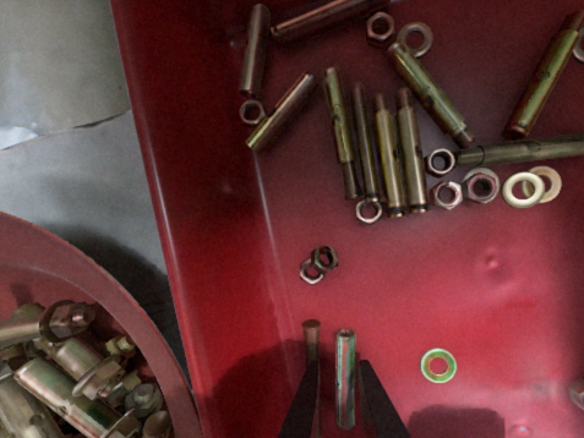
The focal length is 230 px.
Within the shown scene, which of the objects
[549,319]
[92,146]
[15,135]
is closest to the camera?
[549,319]

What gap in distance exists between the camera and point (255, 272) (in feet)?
0.350

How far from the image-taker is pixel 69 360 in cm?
10.7

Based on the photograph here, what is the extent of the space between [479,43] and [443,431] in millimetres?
181

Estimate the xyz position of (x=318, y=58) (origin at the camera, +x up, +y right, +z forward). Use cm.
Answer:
(7.7, 1.5, 10.9)

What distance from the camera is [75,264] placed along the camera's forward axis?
99mm

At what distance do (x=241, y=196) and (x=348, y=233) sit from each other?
52 millimetres

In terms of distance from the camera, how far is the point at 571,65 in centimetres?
8.2

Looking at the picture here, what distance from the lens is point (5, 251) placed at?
114mm

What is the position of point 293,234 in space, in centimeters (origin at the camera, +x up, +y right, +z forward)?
(-0.8, 0.3, 11.4)

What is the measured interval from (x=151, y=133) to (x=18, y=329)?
0.093 m

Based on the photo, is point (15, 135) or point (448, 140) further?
point (15, 135)

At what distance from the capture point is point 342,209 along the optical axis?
108mm

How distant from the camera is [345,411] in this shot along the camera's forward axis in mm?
100

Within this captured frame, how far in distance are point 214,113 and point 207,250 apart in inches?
2.31

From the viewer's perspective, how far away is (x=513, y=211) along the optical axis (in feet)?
0.291

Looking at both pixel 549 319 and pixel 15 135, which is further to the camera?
pixel 15 135
